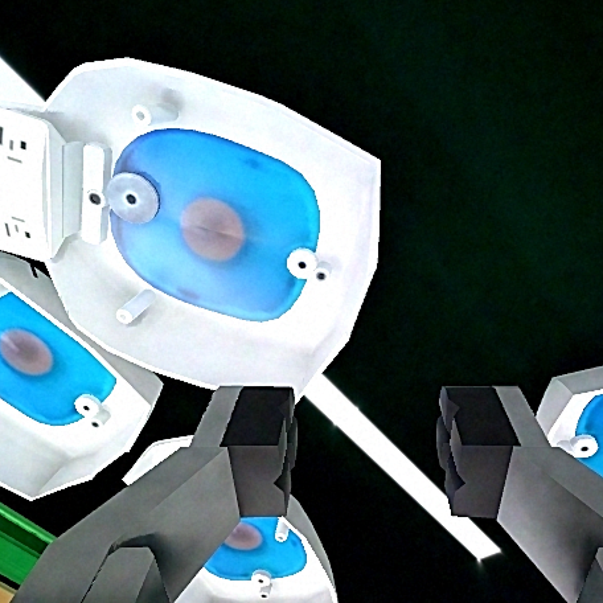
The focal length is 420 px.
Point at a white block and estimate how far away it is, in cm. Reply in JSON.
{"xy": [15, 183], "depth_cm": 11.5}
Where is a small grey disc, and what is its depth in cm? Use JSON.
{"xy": [134, 187], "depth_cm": 12.7}
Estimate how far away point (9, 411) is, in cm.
17.5
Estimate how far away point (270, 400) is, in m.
0.077
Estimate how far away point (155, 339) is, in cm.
14.2
